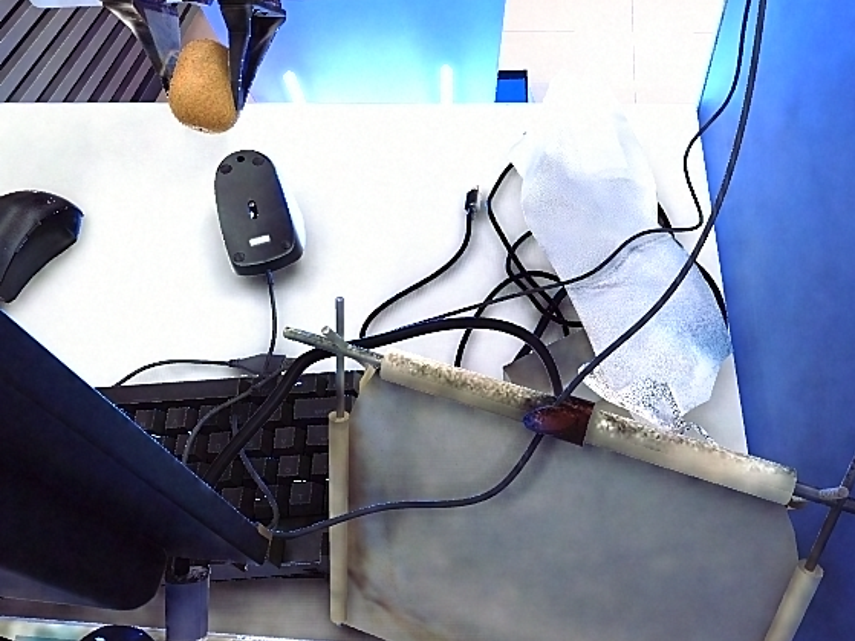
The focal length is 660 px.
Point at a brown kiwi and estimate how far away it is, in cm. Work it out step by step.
Pixel: (210, 81)
Edges: (168, 94), (229, 82)
Size in pixels = sqrt((229 - 168)^2 + (94 - 82)^2) = 62 px
True size: about 4.6 cm
Distance from the camera = focal length * true size / size in pixels = 660 * 4.6 / 62 = 49.0 cm
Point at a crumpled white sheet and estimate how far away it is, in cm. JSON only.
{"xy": [614, 181], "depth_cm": 49.6}
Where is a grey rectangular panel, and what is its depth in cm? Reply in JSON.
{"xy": [603, 562], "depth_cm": 28.5}
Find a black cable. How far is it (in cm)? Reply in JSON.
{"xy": [721, 193], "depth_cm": 27.0}
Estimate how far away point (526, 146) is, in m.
0.527
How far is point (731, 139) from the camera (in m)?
0.479
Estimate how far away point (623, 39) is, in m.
1.910
